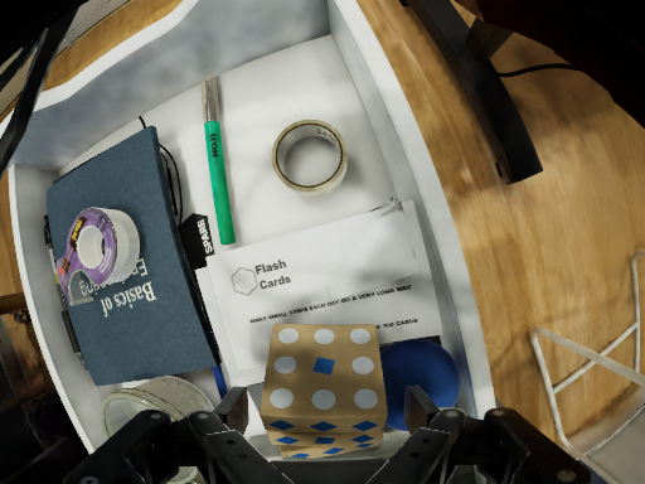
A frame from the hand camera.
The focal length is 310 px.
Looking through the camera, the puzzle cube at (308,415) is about 119 millimetres away.
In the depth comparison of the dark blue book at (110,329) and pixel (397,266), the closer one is pixel (397,266).
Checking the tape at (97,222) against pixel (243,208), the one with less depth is the tape at (97,222).
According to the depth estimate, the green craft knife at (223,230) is 209 millimetres from the camera.
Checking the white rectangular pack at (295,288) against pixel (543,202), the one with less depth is the white rectangular pack at (295,288).
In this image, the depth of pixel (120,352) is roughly 195 millimetres.
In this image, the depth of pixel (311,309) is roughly 183 millimetres.
